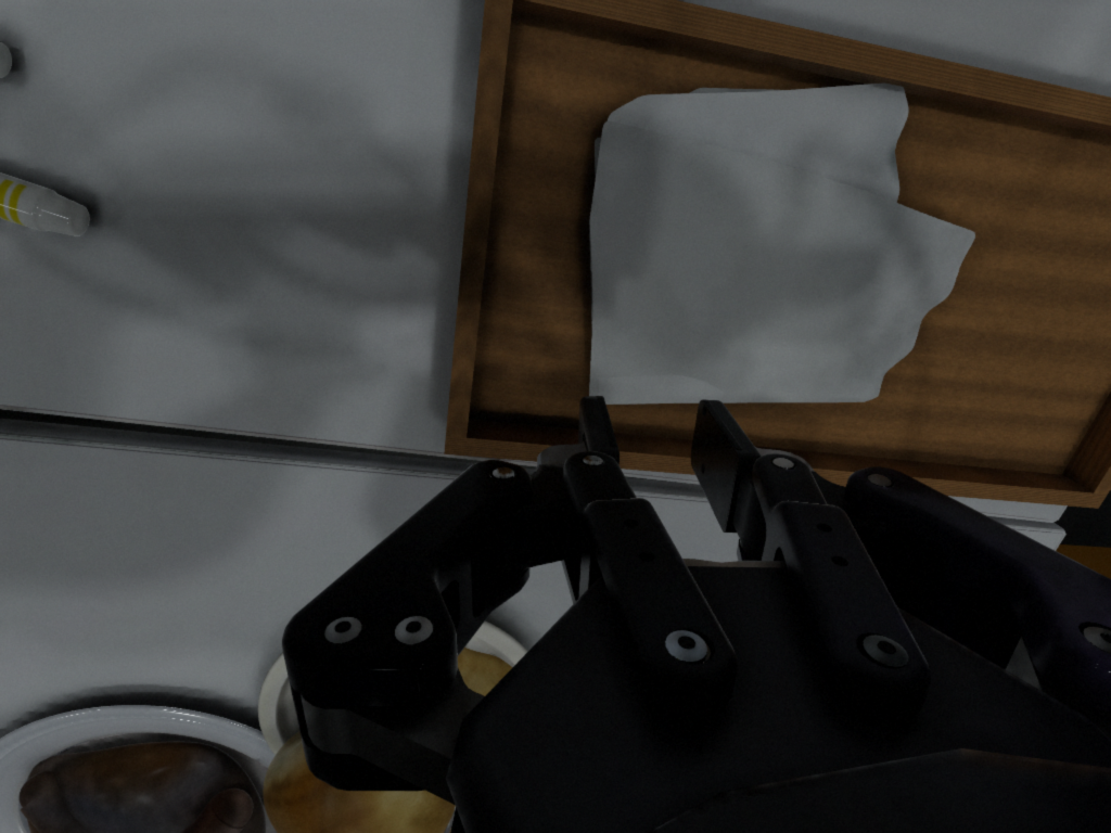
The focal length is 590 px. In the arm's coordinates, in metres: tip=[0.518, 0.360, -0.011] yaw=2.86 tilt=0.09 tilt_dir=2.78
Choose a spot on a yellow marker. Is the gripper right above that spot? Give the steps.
Yellow marker: pixel (30, 199)
Going straight down, the gripper lands at: (605, 353)
Error right in the image ≈ -0.191 m
Error up in the image ≈ 0.053 m
Image right, in the arm's axes = (cos(yaw), sin(yaw)) = (cos(2.86), sin(2.86)) = (-0.961, 0.278)
Image up, in the arm's axes = (-sin(yaw), cos(yaw)) = (-0.278, -0.961)
Move = error right * image right + error up * image up = -0.191 * (-0.961, 0.278) + 0.053 * (-0.278, -0.961) = (0.169, -0.104) m
New position = tip + move = (0.518, 0.360) + (0.169, -0.104) = (0.687, 0.256) m
Length of the move = sqrt(0.169^2 + (-0.104)^2) = 0.198 m
Lined up (within 0.02 m)? 0.198 >= 0.02, so no
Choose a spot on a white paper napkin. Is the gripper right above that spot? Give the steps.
White paper napkin: pixel (793, 278)
Going straight down, the gripper lands at: (605, 353)
Error right in the image ≈ 0.068 m
Error up in the image ≈ 0.032 m
Image right, in the arm's axes = (cos(yaw), sin(yaw)) = (cos(2.86), sin(2.86)) = (-0.961, 0.278)
Image up, in the arm's axes = (-sin(yaw), cos(yaw)) = (-0.278, -0.961)
Move = error right * image right + error up * image up = 0.068 * (-0.961, 0.278) + 0.032 * (-0.278, -0.961) = (-0.074, -0.012) m
New position = tip + move = (0.518, 0.360) + (-0.074, -0.012) = (0.444, 0.348) m
Length of the move = sqrt((-0.074)^2 + (-0.012)^2) = 0.075 m
Lined up (within 0.02 m)? 0.075 >= 0.02, so no
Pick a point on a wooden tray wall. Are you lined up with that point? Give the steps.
Wooden tray wall: pixel (1050, 98)
Going straight down, the gripper lands at: (605, 353)
Error right in the image ≈ 0.143 m
Error up in the image ≈ 0.095 m
Image right, in the arm's axes = (cos(yaw), sin(yaw)) = (cos(2.86), sin(2.86)) = (-0.961, 0.278)
Image up, in the arm's axes = (-sin(yaw), cos(yaw)) = (-0.278, -0.961)
Move = error right * image right + error up * image up = 0.143 * (-0.961, 0.278) + 0.095 * (-0.278, -0.961) = (-0.164, -0.052) m
New position = tip + move = (0.518, 0.360) + (-0.164, -0.052) = (0.354, 0.308) m
Length of the move = sqrt((-0.164)^2 + (-0.052)^2) = 0.172 m
Lined up (within 0.02 m)? 0.172 >= 0.02, so no
